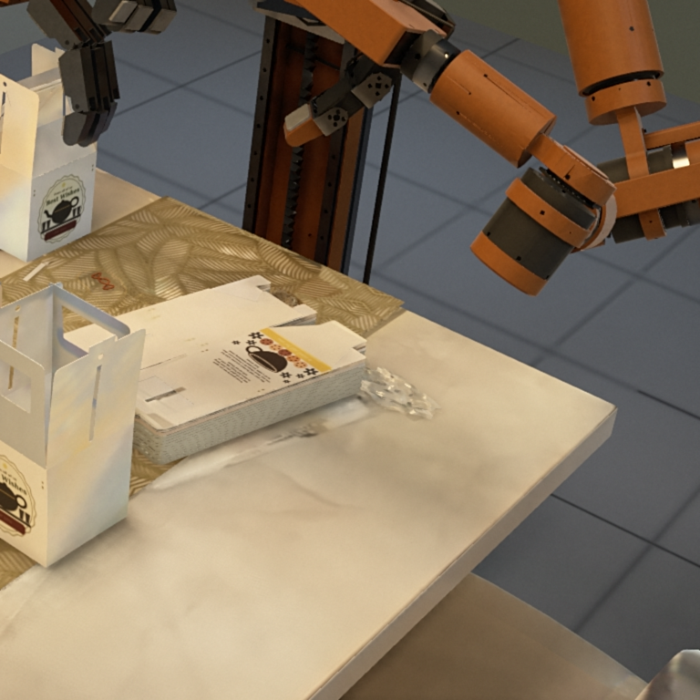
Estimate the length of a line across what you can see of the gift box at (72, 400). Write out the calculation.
Actual span ≈ 21.9 cm
Endpoints: (72, 294), (72, 550)
Span in pixels = 550 - 294 = 256 px
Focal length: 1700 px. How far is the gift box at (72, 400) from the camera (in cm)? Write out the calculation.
Distance from the camera = focal length · actual span / span in pixels = 1700 · 21.9 / 256 = 145.4 cm
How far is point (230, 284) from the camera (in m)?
1.809
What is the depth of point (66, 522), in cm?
143.0
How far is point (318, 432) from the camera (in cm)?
165.6
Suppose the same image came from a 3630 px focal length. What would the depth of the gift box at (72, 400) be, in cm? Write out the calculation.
Distance from the camera = focal length · actual span / span in pixels = 3630 · 21.9 / 256 = 310.5 cm
